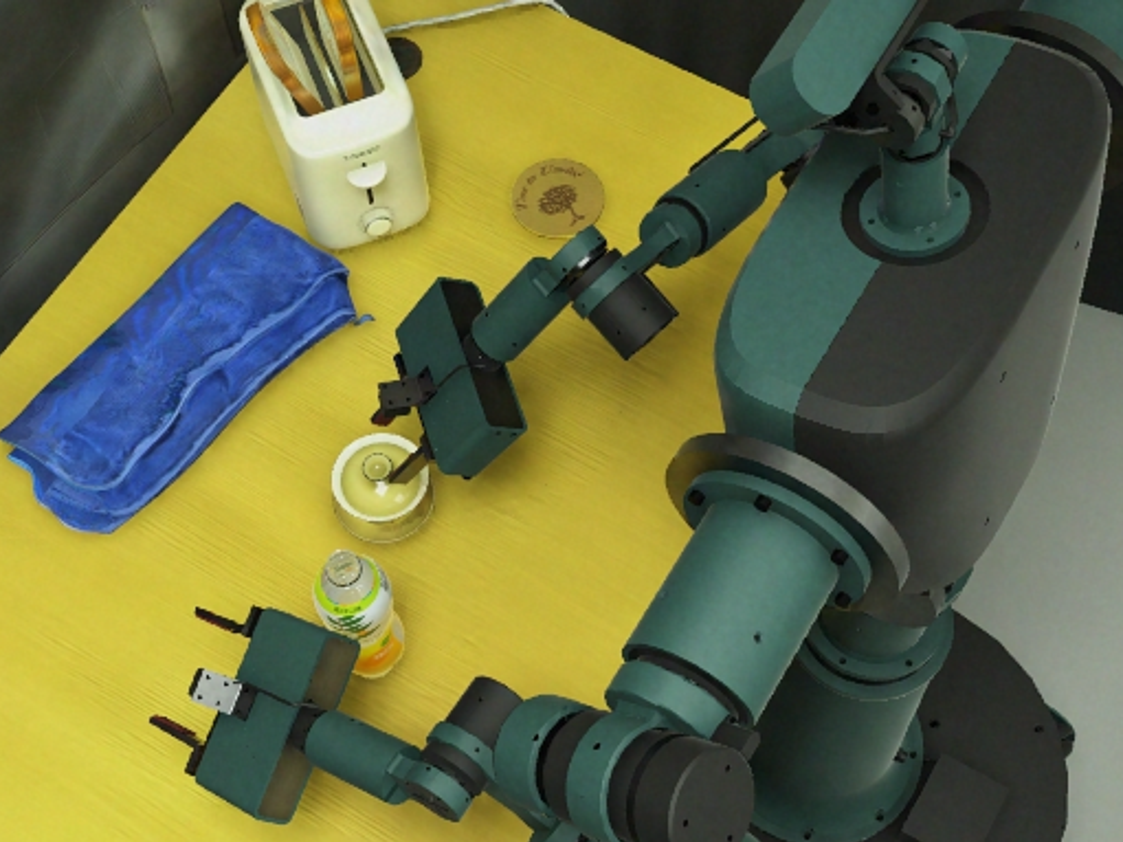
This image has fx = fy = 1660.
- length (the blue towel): 0.4 m.
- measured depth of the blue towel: 1.6 m.
